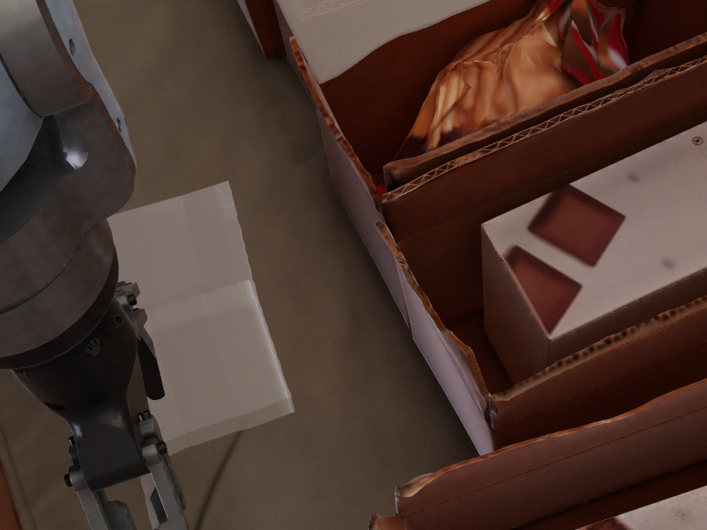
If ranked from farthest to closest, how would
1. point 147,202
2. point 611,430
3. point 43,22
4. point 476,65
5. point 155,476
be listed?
point 147,202
point 476,65
point 611,430
point 155,476
point 43,22

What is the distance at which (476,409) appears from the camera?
57.5cm

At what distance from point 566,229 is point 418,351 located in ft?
0.564

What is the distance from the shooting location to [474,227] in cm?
61.6

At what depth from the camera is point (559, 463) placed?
21.78 inches

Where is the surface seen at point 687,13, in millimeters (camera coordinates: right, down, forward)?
(188, -142, 668)

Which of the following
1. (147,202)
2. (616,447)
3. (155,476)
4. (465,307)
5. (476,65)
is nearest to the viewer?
(155,476)

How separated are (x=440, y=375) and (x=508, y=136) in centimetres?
17.7

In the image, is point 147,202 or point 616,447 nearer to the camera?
point 616,447

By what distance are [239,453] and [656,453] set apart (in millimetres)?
246

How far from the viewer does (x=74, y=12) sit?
0.345 meters

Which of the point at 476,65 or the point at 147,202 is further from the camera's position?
the point at 147,202

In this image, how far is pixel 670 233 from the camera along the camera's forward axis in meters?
0.572

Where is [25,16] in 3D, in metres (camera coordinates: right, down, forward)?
(-0.088, -0.067, 0.318)

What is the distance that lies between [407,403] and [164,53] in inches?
12.29

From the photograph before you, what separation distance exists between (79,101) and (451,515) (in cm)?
32.2

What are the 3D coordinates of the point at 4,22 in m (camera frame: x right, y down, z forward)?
(-0.094, -0.065, 0.317)

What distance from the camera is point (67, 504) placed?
0.714m

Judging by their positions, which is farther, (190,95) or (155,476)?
(190,95)

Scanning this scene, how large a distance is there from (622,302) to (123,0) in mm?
470

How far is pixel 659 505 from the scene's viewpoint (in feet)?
1.716

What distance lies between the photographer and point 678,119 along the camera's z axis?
60.3cm

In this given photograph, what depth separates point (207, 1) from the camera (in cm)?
84.8
